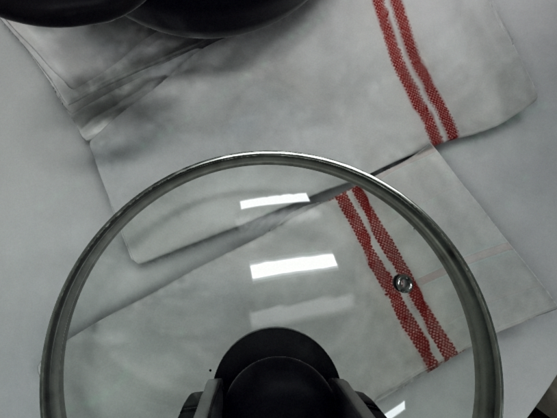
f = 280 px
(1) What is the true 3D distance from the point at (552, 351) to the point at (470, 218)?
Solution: about 0.119 m
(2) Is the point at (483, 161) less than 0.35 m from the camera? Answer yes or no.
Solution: yes
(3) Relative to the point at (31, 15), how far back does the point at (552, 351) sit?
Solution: about 0.128 m
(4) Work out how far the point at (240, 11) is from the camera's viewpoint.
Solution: about 0.185 m
